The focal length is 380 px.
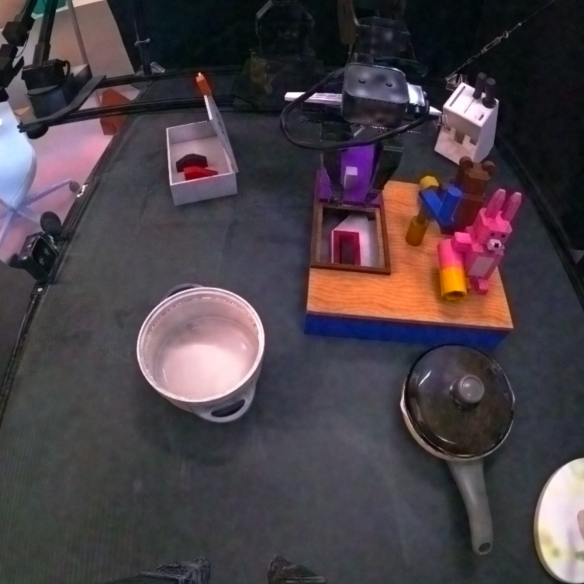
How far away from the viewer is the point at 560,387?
365mm

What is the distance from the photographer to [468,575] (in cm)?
25.6

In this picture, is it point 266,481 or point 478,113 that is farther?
point 478,113

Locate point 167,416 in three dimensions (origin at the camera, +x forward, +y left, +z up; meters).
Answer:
(0.342, 0.119, -0.120)

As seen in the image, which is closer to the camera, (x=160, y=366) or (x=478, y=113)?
(x=160, y=366)

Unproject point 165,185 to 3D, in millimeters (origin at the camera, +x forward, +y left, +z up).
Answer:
(540, 188, 160)

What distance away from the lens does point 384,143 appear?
0.347 meters

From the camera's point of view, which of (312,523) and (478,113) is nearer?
(312,523)

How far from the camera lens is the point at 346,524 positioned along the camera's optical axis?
290mm

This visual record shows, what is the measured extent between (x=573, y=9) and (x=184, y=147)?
2.245ft

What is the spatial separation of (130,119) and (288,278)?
51.0 cm

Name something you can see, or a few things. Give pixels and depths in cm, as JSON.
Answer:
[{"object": "round cooking pot", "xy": [214, 348], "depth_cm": 38.4}, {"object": "frying pan", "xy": [479, 512], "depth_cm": 26.0}, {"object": "round cookware", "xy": [470, 392], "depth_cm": 30.3}, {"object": "rabbit", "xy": [475, 262], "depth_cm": 35.9}]

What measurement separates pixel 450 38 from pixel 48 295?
950 millimetres

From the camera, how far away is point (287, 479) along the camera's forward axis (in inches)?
12.33

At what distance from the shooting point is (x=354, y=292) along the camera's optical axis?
37.8cm

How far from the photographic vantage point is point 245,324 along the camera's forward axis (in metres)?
0.381

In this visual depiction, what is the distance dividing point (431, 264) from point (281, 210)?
0.214 m

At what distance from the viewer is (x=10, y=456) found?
0.299 metres
